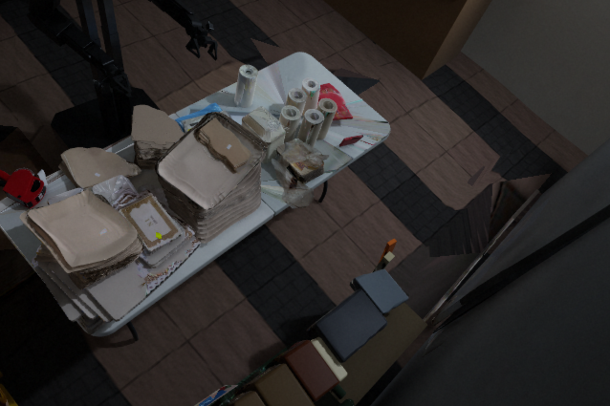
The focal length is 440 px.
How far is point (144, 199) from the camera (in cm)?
169.4
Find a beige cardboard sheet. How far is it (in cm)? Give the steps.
Location: (162, 128)
Opposite edges: (131, 121), (179, 128)
Size in pixels = √((179 − 131)² + (128 − 121)²) = 49 px
Physical size ≈ 21.0 cm
Distance = focal length × physical size / size in pixels = 440 × 21.0 / 49 = 188.6 cm
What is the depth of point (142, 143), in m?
1.933
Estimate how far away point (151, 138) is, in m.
1.950
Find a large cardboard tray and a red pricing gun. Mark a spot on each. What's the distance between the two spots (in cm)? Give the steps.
Large cardboard tray: pixel (196, 163), depth ≈ 171.2 cm
Red pricing gun: pixel (19, 180), depth ≈ 178.8 cm
Offset across the image ≈ 74.0 cm
Depth offset = 178.8 − 171.2 = 7.6 cm
Total distance = √(offset across the image² + depth offset²) = √(74.0² + 7.6²) = 74.4 cm
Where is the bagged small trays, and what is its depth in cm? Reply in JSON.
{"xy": [295, 155], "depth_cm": 205.8}
